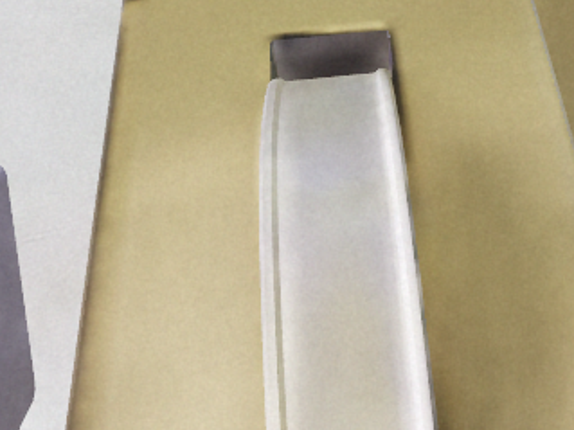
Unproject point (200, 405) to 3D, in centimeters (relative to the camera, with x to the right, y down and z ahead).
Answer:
(-1.0, 2.3, 14.5)

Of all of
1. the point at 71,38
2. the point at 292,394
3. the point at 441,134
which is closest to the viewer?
the point at 292,394

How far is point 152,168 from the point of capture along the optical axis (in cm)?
17.5

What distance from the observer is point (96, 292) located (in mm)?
160

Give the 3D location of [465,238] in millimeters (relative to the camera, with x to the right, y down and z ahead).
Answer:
(24, 3, 159)

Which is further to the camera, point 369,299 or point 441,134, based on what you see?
point 441,134

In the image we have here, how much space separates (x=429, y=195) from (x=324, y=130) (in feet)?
0.072

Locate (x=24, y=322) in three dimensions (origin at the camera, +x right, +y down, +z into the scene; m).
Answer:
(-0.017, 0.007, 0.080)

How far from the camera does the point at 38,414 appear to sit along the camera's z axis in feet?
1.736

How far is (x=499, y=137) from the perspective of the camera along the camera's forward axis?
17.1 centimetres

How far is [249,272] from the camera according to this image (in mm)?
159

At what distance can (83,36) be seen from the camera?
71.8 cm

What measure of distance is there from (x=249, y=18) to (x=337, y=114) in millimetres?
49

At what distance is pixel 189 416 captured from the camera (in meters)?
0.144

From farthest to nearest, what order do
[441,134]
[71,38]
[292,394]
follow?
[71,38] → [441,134] → [292,394]

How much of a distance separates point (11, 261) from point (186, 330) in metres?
0.077

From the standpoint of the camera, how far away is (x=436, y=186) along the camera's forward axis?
166 mm

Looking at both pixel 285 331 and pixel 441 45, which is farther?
pixel 441 45

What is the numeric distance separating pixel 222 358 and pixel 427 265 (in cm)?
3.0

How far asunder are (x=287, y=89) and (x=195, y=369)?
0.144ft

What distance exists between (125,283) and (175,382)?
1.9 cm

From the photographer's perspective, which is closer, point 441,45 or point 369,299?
point 369,299

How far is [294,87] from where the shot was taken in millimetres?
169
